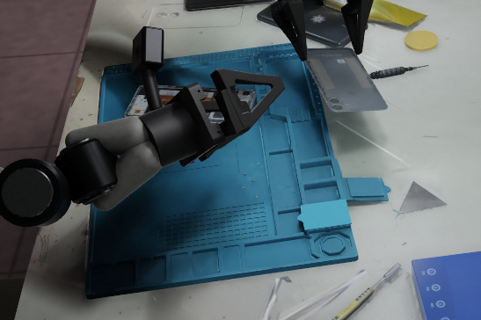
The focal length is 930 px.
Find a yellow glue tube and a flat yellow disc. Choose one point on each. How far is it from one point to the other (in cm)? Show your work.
Yellow glue tube: pixel (382, 6), depth ≈ 140.9 cm
Flat yellow disc: pixel (426, 43), depth ≈ 135.3 cm
Offset across the image ≈ 8.7 cm
Depth offset = 140.9 − 135.3 = 5.6 cm
Straight-line distance = √(offset across the image² + depth offset²) = √(8.7² + 5.6²) = 10.3 cm
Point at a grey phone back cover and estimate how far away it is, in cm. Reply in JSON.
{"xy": [346, 78], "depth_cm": 118.9}
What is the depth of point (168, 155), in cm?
91.3
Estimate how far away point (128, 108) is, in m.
1.255
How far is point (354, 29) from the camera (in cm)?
126.1
